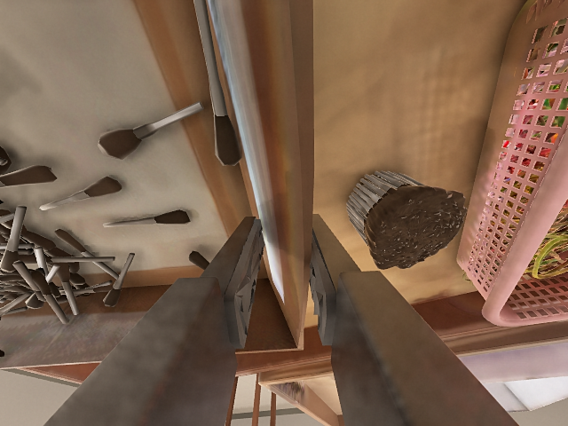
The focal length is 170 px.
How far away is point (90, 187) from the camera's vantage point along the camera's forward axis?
0.074 meters

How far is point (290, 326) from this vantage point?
0.278 ft

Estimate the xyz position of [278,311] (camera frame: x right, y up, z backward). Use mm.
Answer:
(-3, -57, -95)

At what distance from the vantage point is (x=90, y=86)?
5.6 cm

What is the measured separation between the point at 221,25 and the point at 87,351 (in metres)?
0.162

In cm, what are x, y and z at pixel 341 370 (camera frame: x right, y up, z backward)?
(1.0, -2.8, -3.0)

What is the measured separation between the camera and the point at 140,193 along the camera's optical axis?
78mm

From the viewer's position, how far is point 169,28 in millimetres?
49

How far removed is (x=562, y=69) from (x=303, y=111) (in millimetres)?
146

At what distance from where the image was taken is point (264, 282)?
111mm

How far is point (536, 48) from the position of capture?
0.242 feet

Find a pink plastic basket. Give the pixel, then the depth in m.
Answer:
(549, 207), 0.078 m

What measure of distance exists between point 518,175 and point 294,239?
158mm

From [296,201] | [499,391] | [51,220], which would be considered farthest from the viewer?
[499,391]

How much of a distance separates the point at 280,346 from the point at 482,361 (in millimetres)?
294

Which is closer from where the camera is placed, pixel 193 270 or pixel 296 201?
pixel 296 201

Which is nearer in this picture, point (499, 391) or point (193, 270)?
point (193, 270)

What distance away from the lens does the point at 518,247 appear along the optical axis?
0.312 ft
